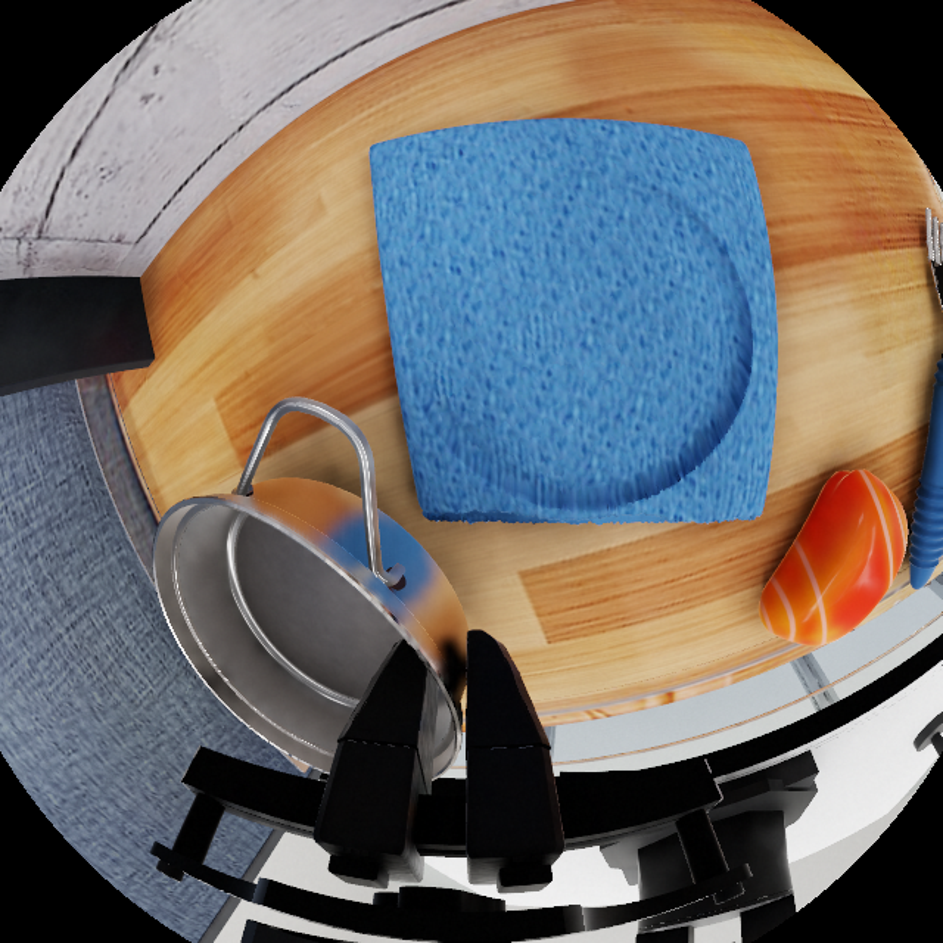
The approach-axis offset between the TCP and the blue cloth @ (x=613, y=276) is 1.1 inches.
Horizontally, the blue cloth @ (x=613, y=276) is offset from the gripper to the right.
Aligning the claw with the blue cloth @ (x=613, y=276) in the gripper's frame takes 1.6 inches right and 3.7 inches up.
